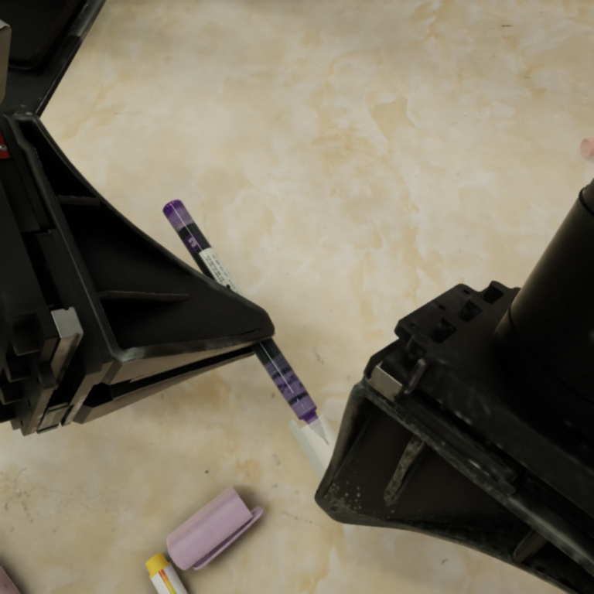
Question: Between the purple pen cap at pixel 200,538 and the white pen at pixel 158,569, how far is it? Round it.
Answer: roughly 3 cm

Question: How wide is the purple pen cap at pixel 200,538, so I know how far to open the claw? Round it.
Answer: My estimate is 2 cm.

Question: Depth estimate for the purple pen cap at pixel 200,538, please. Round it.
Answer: 26 cm or so.

